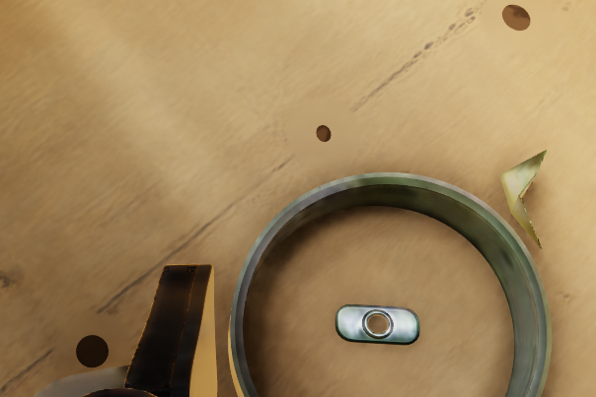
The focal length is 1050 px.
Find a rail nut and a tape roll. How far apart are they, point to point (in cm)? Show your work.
Rail nut: at (396, 319), depth ≈ 29.2 cm
Tape roll: at (524, 301), depth ≈ 28.1 cm
Offset in the image plane ≈ 3.4 cm
Depth offset = 29.2 − 28.1 = 1.1 cm
Straight-line distance = √(offset in the image plane² + depth offset²) = √(3.4² + 1.1²) = 3.6 cm
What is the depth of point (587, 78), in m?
0.314
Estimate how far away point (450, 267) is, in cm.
29.8
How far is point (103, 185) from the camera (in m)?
0.308
